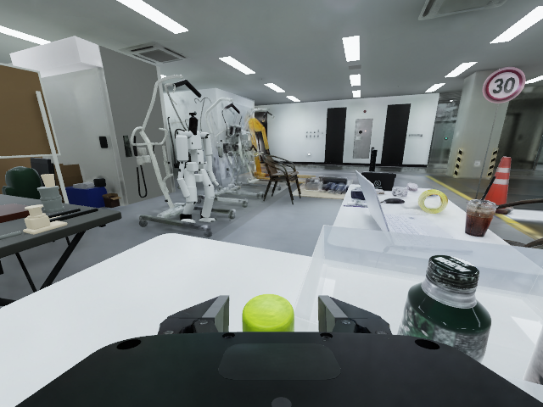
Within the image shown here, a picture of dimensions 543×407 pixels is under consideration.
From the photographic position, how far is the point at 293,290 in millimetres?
389

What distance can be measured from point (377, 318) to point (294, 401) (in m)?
0.085

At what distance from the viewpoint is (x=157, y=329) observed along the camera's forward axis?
0.309 m

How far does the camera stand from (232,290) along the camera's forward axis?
39.0 cm

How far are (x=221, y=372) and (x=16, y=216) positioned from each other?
1.476 m

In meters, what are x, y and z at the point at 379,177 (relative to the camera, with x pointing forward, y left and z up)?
(1.622, -0.778, 0.186)

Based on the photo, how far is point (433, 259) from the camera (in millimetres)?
214

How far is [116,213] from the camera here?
3.553ft

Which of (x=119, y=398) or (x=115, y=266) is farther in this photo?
(x=115, y=266)

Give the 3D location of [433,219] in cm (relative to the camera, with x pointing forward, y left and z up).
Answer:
(104.4, -75.2, -7.3)

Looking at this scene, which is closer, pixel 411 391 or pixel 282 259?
pixel 411 391

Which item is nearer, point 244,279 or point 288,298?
point 288,298

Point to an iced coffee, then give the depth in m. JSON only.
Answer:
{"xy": [478, 212], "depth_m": 0.818}

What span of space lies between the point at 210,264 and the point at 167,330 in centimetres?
40.2

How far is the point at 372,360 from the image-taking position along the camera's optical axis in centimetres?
4.5

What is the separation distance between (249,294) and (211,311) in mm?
287

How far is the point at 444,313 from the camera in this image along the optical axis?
0.197 m

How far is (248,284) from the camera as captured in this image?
15.98 inches
